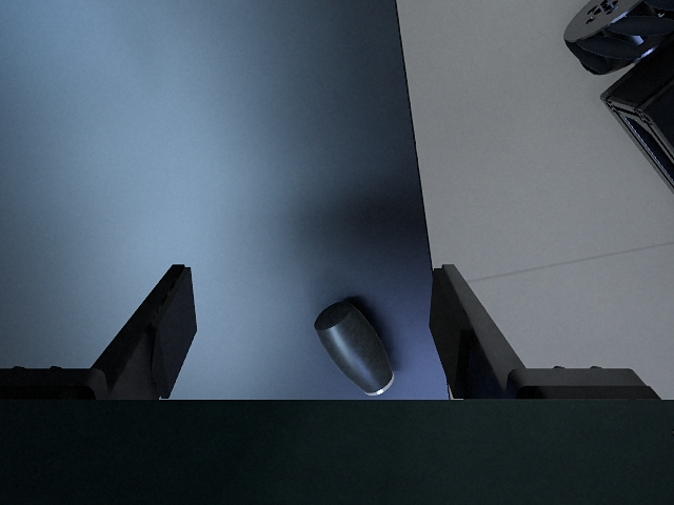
point-to-point distance the black barrel-shaped cylinder @ x=359, y=351–pixel x=639, y=482 - 19 centimetres.
point-to-point distance pixel x=630, y=468–pixel x=338, y=490 - 5 centimetres.
point-to-point distance pixel x=1, y=441–pixel x=650, y=445 - 11 centimetres.
point-to-point distance pixel x=97, y=497–pixel x=610, y=477 - 8 centimetres.
